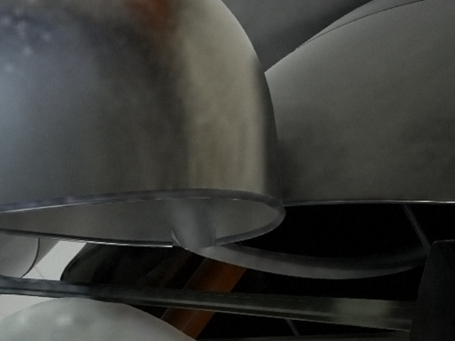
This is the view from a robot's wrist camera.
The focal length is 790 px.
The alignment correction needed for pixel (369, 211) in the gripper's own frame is 3.6 inches to the right and 3.8 inches down.
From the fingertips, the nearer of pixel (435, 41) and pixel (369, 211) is pixel (435, 41).
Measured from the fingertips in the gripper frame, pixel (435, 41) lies 3.3 inches to the right, 0.4 inches down and 3.7 inches forward.
